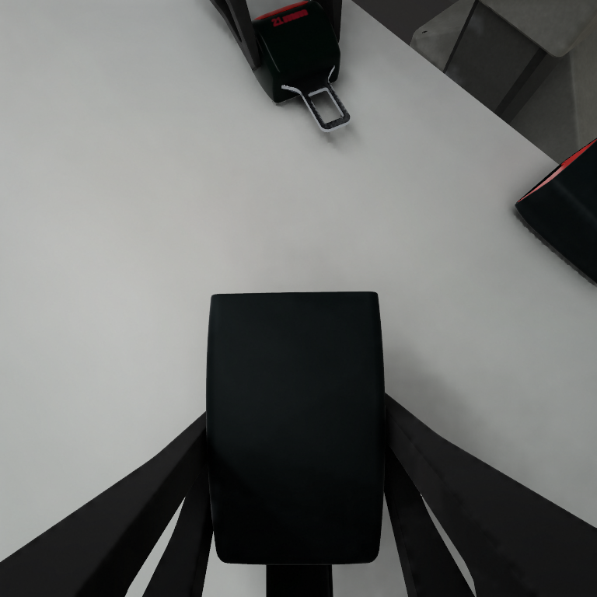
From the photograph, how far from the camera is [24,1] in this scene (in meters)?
0.239

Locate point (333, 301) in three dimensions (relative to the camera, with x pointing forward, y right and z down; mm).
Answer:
(91, 10, 1)

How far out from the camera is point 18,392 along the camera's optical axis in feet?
0.563

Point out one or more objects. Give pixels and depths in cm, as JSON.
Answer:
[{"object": "black seat belt buckle", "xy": [303, 458], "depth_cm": 8.5}, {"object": "black belt extender", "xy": [285, 59], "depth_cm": 19.1}]

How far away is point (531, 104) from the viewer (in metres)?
0.625

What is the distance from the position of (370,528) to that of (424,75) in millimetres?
256

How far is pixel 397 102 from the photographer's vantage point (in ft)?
0.705

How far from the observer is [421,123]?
0.692 ft

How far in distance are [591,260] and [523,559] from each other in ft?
0.615

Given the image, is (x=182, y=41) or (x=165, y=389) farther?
(x=182, y=41)

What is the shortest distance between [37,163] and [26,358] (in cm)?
12.1

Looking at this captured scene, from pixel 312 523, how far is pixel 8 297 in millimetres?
201

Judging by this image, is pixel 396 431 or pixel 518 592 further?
pixel 396 431

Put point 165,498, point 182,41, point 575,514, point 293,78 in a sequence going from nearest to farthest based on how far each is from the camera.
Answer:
point 165,498 → point 575,514 → point 293,78 → point 182,41

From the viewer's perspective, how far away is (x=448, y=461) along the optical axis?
64 mm

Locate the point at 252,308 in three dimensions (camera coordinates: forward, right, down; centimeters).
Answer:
(9.1, -1.3, 0.3)

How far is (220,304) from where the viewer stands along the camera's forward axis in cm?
9.2

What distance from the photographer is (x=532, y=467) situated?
0.529 ft
